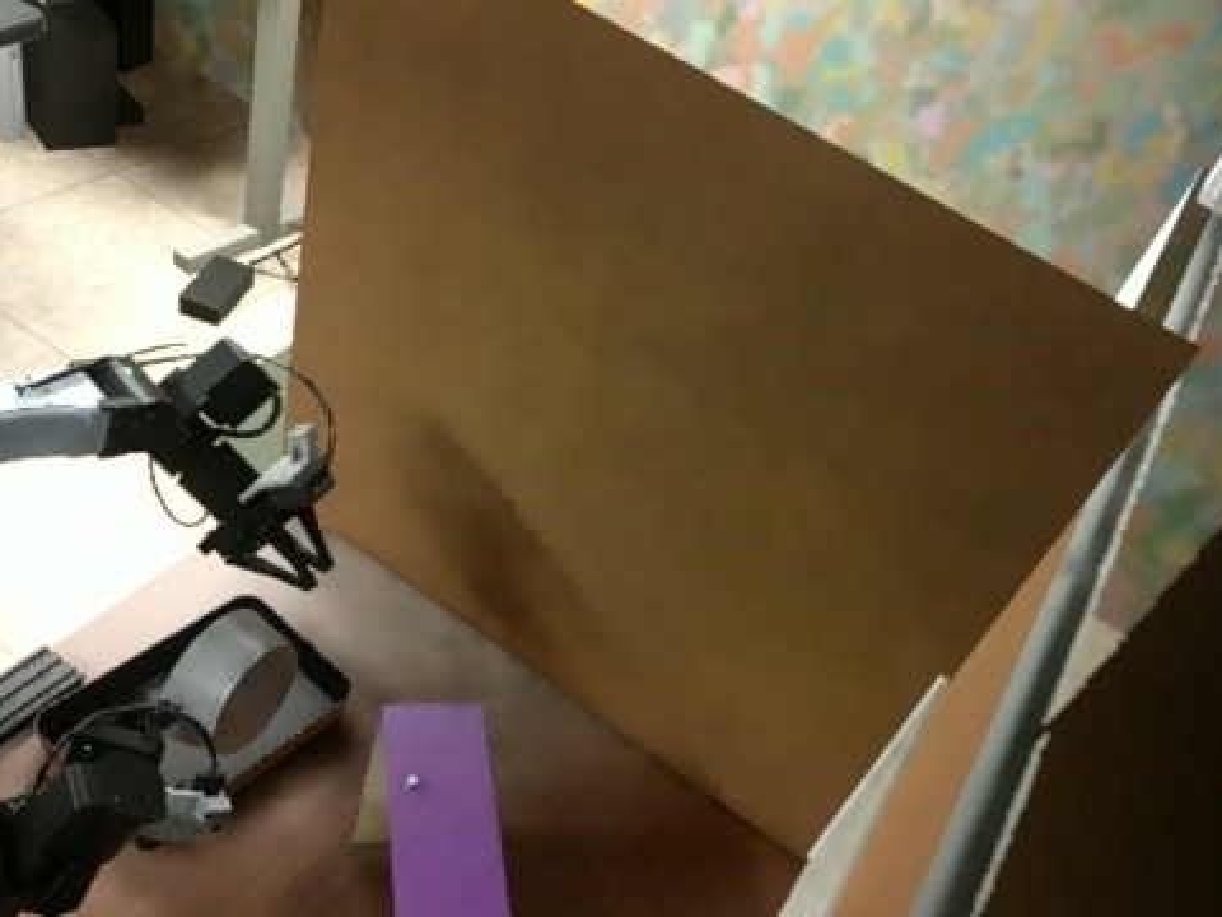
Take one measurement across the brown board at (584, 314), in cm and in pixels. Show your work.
Physical span: about 81.0 cm
Edge pixels: (310, 124), (1005, 606)
Apparent span = sqrt((1005 - 310)^2 + (606 - 124)^2) = 846 px
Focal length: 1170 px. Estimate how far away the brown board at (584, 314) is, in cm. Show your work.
Depth = focal length * physical span / apparent span = 1170 * 81.0 / 846 = 112.0 cm
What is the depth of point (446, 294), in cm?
118.4
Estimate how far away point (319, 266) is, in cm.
125.4
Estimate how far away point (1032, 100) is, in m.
2.482
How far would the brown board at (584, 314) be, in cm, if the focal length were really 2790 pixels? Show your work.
Depth = focal length * physical span / apparent span = 2790 * 81.0 / 846 = 267.1 cm
